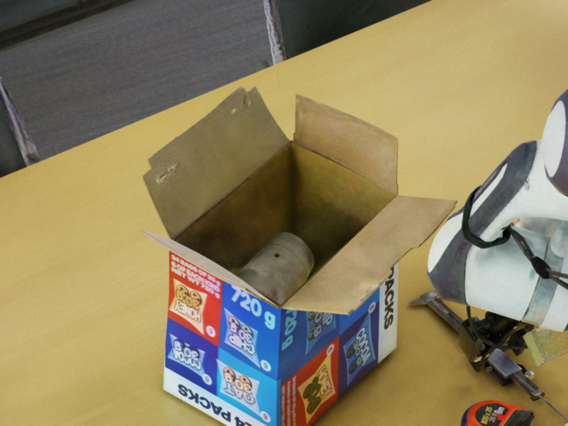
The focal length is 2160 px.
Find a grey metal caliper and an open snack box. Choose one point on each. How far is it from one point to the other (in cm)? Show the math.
Grey metal caliper: at (501, 362), depth ~ 257.3 cm
Open snack box: at (262, 347), depth ~ 237.2 cm
Gap across the image ~ 28.5 cm
Depth gap = 257.3 - 237.2 = 20.1 cm
Total distance = sqrt(gap across the image**2 + depth gap**2) = sqrt(28.5**2 + 20.1**2) = 34.9 cm
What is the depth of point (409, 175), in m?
2.885
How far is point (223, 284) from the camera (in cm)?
236.8
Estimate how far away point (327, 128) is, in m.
2.504
